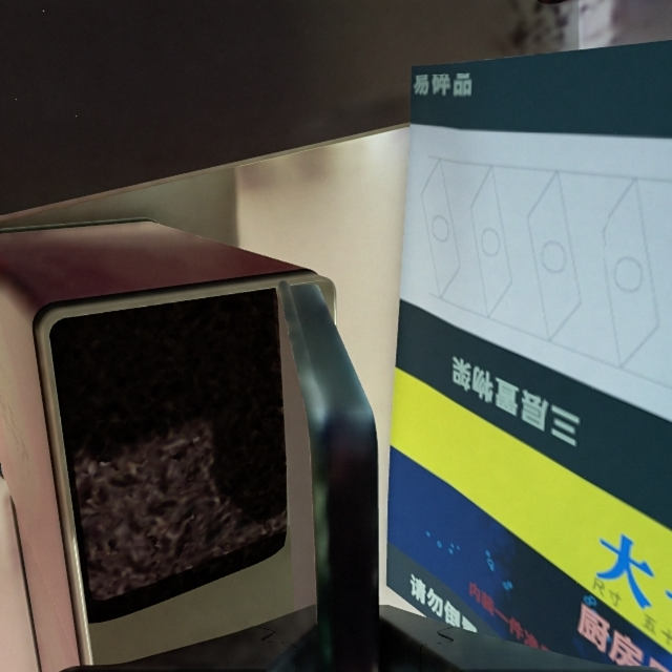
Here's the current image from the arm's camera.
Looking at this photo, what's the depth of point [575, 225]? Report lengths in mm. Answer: 307mm
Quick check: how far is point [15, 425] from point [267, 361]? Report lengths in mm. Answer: 97mm
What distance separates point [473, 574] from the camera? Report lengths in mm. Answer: 436mm
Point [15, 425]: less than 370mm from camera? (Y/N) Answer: Y
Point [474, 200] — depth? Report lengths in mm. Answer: 372mm
